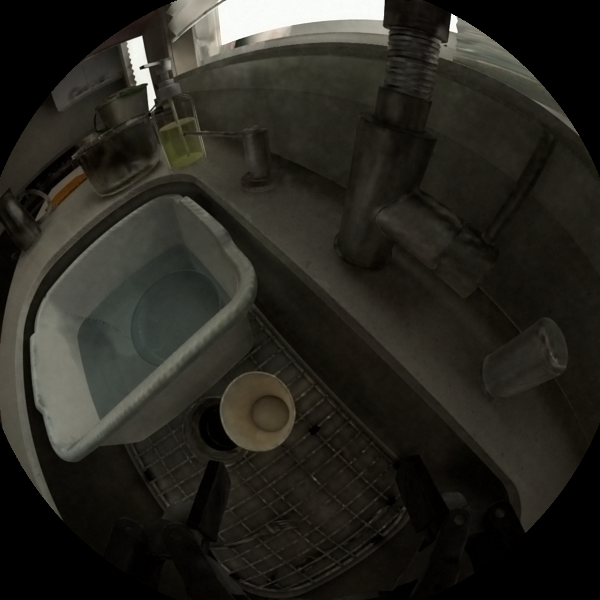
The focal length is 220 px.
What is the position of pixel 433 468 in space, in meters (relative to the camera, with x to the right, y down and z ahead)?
(0.177, 0.223, 0.198)

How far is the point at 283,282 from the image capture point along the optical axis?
236mm

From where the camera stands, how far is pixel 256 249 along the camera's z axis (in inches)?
9.59

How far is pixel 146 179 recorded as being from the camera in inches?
11.52

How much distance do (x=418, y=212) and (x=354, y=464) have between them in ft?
1.203

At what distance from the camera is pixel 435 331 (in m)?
0.153

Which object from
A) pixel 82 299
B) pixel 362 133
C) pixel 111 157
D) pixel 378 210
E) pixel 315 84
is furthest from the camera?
pixel 82 299

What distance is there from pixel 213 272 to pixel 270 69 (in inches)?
12.49

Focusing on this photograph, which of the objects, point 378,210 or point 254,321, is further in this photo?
point 254,321

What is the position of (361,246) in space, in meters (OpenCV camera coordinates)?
(0.046, -0.039, 0.159)

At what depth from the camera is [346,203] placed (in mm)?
146

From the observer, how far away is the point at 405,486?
70 millimetres

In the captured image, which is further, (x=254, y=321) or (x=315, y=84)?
(x=254, y=321)

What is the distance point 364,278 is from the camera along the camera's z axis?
0.178 meters

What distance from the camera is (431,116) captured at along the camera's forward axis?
0.379 ft

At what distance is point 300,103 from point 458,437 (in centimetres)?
38.4

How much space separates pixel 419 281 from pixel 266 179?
0.665ft
